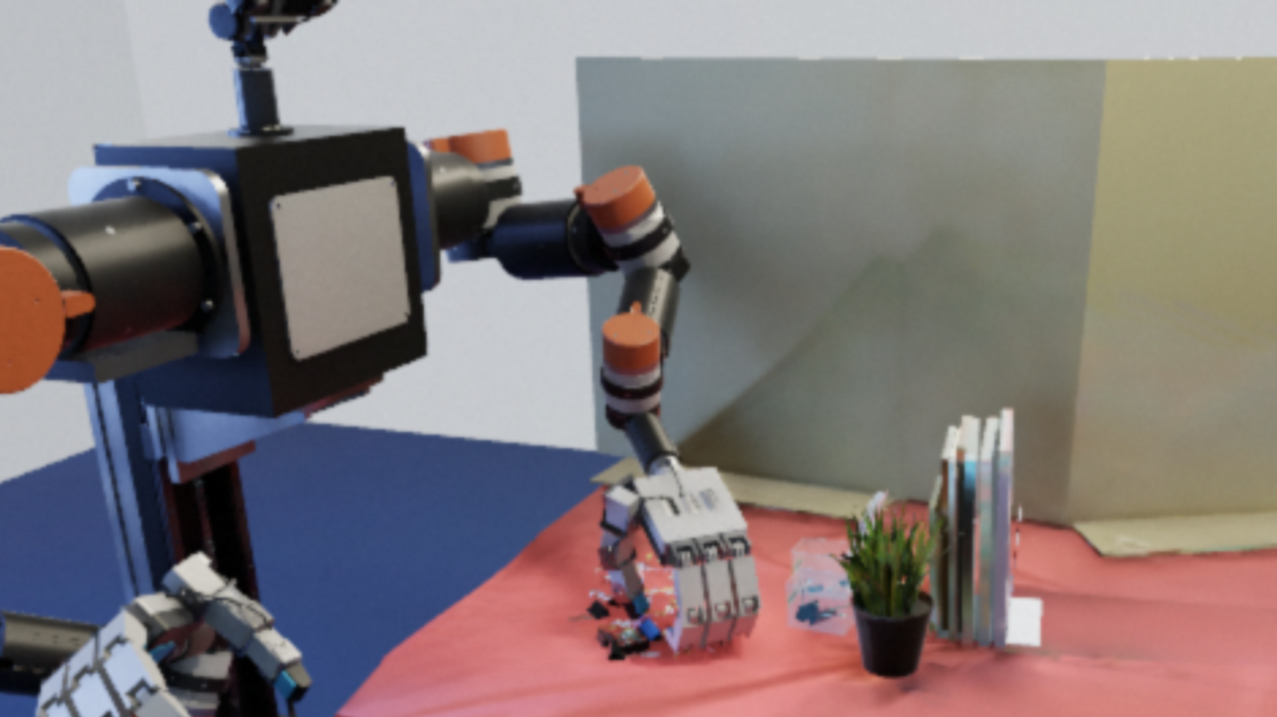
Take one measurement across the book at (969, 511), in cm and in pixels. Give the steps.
True span: about 26.2 cm
Endpoints: (967, 643), (972, 421)
Span in pixels = sqrt((972 - 967)^2 + (643 - 421)^2) = 222 px
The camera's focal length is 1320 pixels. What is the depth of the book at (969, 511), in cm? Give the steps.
Distance from the camera = focal length * true span / span in pixels = 1320 * 26.2 / 222 = 155.8 cm
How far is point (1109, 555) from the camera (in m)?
1.739
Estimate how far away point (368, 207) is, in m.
1.518
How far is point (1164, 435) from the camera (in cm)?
184.5
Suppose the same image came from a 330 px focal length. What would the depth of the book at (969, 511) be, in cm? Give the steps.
Distance from the camera = focal length * true span / span in pixels = 330 * 26.2 / 222 = 38.9 cm
